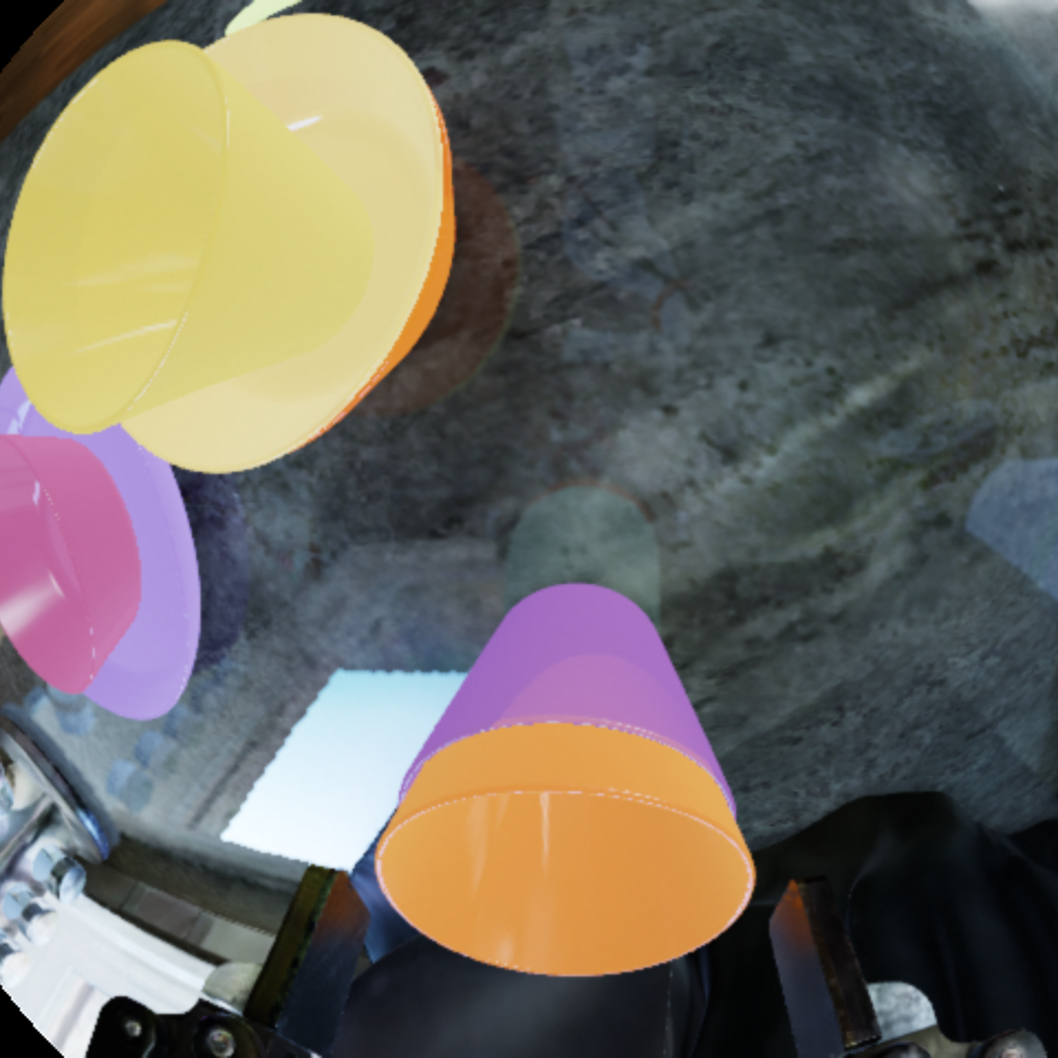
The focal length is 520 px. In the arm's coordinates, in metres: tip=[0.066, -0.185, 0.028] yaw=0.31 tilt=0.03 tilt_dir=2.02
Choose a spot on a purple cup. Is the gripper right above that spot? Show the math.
Purple cup: pixel (543, 673)
Where the gripper would land: (576, 676)
Error right in the image: about -0.005 m
Error up in the image: about 0.033 m
Image right, in the arm's axes = (cos(yaw), sin(yaw)) = (cos(0.31), sin(0.31)) = (0.952, 0.305)
Image up, in the arm's axes = (-sin(yaw), cos(yaw)) = (-0.305, 0.952)
Move = error right * image right + error up * image up = -0.005 * (0.952, 0.305) + 0.033 * (-0.305, 0.952) = (-0.015, 0.030) m
Goal = tip + move = (0.066, -0.185) + (-0.015, 0.030) = (0.051, -0.155) m
Length of the move = sqrt((-0.015)^2 + 0.030^2) = 0.034 m
Lined up (within 0.02 m)? 0.034 >= 0.02, so no
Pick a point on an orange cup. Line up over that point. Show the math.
Orange cup: pixel (499, 843)
Where the gripper would land: (576, 676)
Error right in the image: about -0.021 m
Error up in the image: about -0.028 m
Image right, in the arm's axes = (cos(yaw), sin(yaw)) = (cos(0.31), sin(0.31)) = (0.952, 0.305)
Image up, in the arm's axes = (-sin(yaw), cos(yaw)) = (-0.305, 0.952)
Move = error right * image right + error up * image up = -0.021 * (0.952, 0.305) + (-0.028) * (-0.305, 0.952) = (-0.011, -0.033) m
Goal = tip + move = (0.066, -0.185) + (-0.011, -0.033) = (0.055, -0.218) m
Length of the move = sqrt((-0.011)^2 + (-0.033)^2) = 0.035 m
Lined up already (within 0.02 m)? 0.035 >= 0.02, so no
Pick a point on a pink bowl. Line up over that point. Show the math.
Pink bowl: pixel (89, 556)
Where the gripper would land: (576, 676)
Error right in the image: about -0.183 m
Error up in the image: about 0.046 m
Image right, in the arm's axes = (cos(yaw), sin(yaw)) = (cos(0.31), sin(0.31)) = (0.952, 0.305)
Image up, in the arm's axes = (-sin(yaw), cos(yaw)) = (-0.305, 0.952)
Move = error right * image right + error up * image up = -0.183 * (0.952, 0.305) + 0.046 * (-0.305, 0.952) = (-0.188, -0.012) m
Goal = tip + move = (0.066, -0.185) + (-0.188, -0.012) = (-0.122, -0.197) m
Length of the move = sqrt((-0.188)^2 + (-0.012)^2) = 0.188 m
Lined up already (within 0.02 m)? 0.188 >= 0.02, so no
